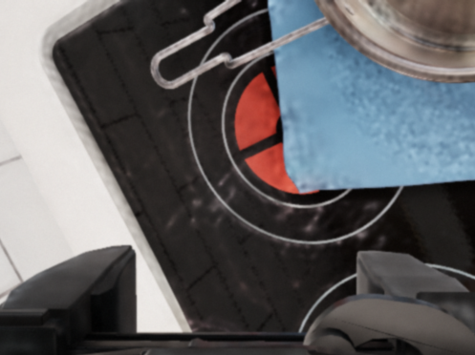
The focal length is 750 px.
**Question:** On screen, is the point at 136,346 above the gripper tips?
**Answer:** no

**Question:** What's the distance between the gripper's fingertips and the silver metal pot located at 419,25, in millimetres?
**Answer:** 118 mm

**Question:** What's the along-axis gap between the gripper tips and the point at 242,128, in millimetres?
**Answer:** 116 mm

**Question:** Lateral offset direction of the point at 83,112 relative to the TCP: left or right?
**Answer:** left

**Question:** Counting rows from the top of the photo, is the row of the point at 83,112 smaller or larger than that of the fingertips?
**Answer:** smaller

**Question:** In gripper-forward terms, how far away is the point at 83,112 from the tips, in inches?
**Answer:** 5.6 in

